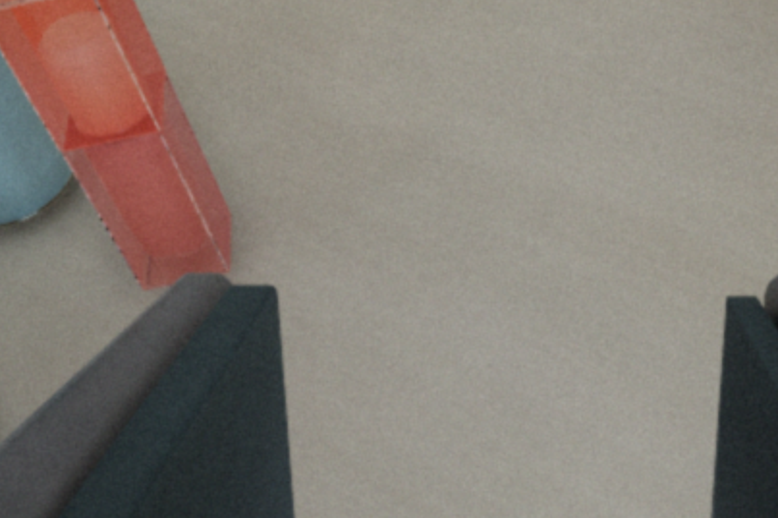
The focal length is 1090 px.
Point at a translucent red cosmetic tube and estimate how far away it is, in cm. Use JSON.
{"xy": [68, 16], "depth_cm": 18.8}
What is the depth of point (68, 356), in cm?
23.3
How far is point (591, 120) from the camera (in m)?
0.26
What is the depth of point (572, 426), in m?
0.20
